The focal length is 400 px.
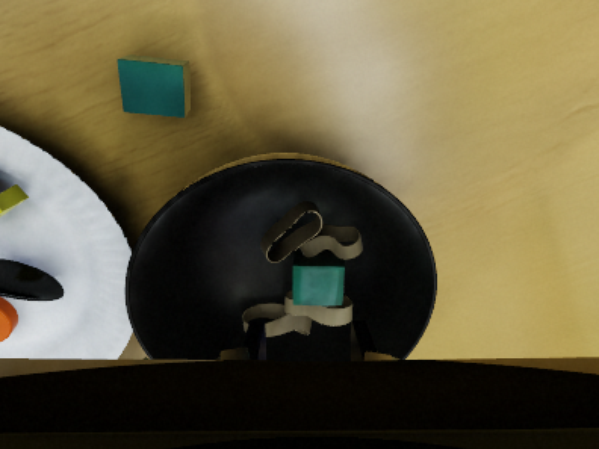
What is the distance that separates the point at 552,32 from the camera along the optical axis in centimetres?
23.2

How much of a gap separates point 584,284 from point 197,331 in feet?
0.998

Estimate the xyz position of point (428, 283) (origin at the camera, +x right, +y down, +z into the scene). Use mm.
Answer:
(73, 33, 225)

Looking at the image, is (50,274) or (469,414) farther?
(50,274)

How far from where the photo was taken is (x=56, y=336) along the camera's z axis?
0.960ft

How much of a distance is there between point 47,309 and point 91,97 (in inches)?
6.10

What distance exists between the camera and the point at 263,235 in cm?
26.9

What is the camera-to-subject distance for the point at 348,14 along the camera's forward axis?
0.717ft

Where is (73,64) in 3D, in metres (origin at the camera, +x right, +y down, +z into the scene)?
(-0.124, -0.088, 0.217)

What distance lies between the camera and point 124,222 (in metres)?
0.261

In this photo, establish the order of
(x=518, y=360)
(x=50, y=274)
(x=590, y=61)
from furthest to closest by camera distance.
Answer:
1. (x=50, y=274)
2. (x=590, y=61)
3. (x=518, y=360)

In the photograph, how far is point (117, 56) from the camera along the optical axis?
218 millimetres

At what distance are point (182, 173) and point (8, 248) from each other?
4.91 inches

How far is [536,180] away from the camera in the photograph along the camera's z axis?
27.5cm

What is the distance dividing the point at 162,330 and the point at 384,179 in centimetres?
17.0

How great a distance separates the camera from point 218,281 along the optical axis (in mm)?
277

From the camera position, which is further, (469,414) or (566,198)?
(566,198)
